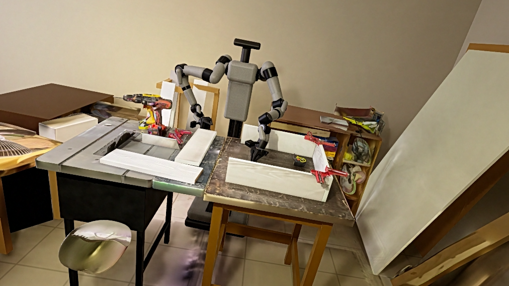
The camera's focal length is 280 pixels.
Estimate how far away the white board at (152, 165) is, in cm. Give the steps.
Real size ≈ 46.0 cm
Edges: (105, 155), (199, 176)
Size in the image = sqrt((199 - 105)^2 + (176 - 155)^2) = 96 px
Distance from the camera = focal length * real size / size in the image = 280 * 46.0 / 96 = 134.2 cm
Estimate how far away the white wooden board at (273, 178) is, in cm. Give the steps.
Real size ≈ 46.7 cm
Edges: (227, 169), (325, 189)
Size in the image = sqrt((325 - 227)^2 + (189 - 169)^2) = 100 px
Distance from the camera = focal length * real size / size in the image = 280 * 46.7 / 100 = 130.8 cm
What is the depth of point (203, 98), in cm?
290.1
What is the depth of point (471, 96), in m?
2.03
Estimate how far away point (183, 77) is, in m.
2.01
